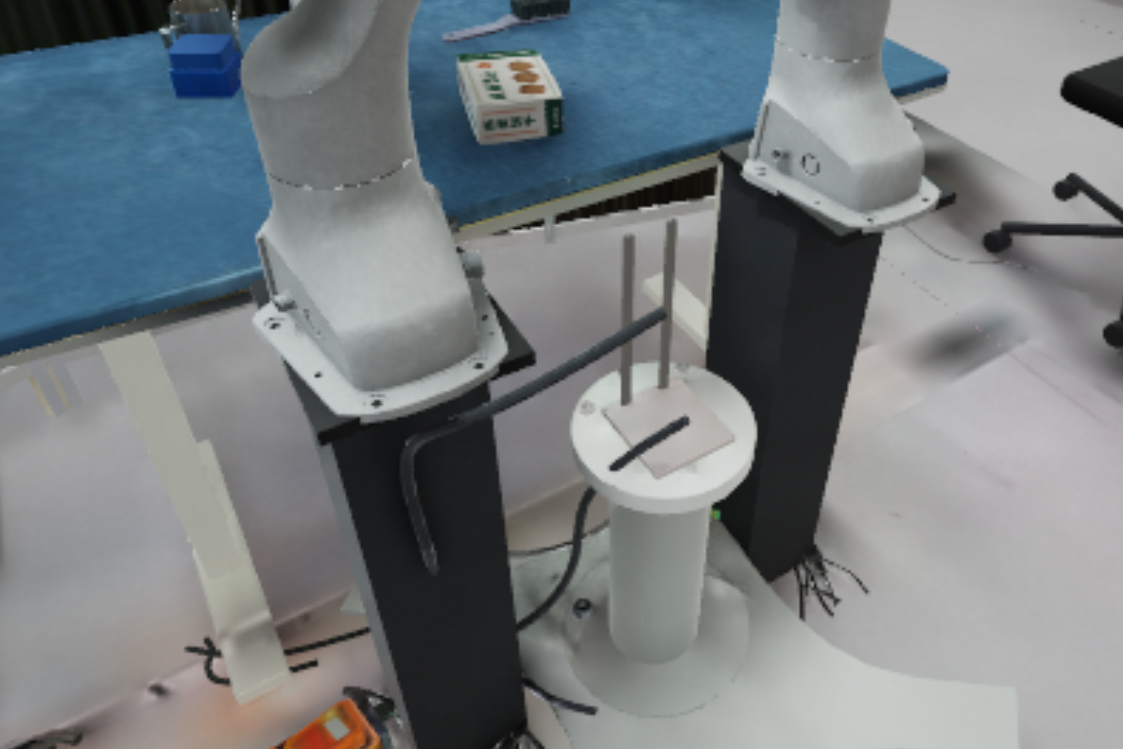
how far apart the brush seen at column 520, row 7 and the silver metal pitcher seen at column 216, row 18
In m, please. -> Estimated: 0.389 meters.
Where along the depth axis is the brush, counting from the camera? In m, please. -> It's 1.251 meters away.
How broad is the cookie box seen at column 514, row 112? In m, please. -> Approximately 0.112 meters.
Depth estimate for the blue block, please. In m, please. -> 1.013 meters.
